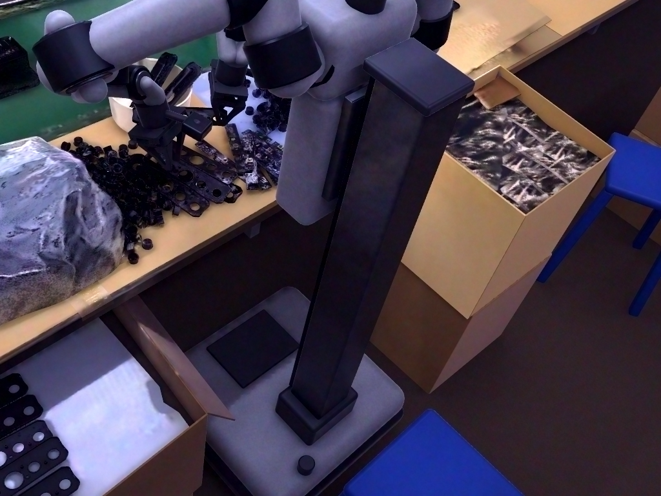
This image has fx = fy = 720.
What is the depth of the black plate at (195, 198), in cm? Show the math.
Actual size ≈ 18.6 cm
Edge pixels: (130, 159), (204, 210)
Apparent size = √((204 - 130)² + (210 - 159)²) = 90 px
Distance = focal length · actual size / apparent size = 720 · 18.6 / 90 = 148.8 cm
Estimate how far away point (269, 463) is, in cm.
169.9
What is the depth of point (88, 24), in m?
0.875
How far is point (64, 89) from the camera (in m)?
0.883
